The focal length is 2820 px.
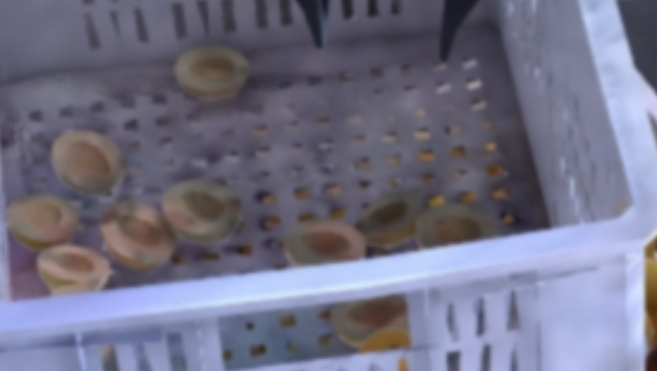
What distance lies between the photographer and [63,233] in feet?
5.583

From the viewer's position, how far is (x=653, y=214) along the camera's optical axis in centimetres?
132.1

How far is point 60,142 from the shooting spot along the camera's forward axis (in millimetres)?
1752

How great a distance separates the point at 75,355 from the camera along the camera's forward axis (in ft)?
4.366

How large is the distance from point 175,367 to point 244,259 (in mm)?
92

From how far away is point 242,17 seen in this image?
1.820 meters

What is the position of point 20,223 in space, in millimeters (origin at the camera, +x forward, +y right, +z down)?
(1701, -185, 23)

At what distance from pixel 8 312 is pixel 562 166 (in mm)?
414

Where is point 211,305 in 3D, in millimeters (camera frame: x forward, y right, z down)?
(1297, -54, 55)

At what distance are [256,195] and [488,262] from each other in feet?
1.474

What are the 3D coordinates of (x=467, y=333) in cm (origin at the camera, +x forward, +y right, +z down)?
(135.4, 6.7, 7.1)

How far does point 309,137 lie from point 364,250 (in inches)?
5.04

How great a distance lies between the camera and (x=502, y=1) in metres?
1.817

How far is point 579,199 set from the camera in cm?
153.0

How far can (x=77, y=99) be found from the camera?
1.819m

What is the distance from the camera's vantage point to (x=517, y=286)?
1.330 m
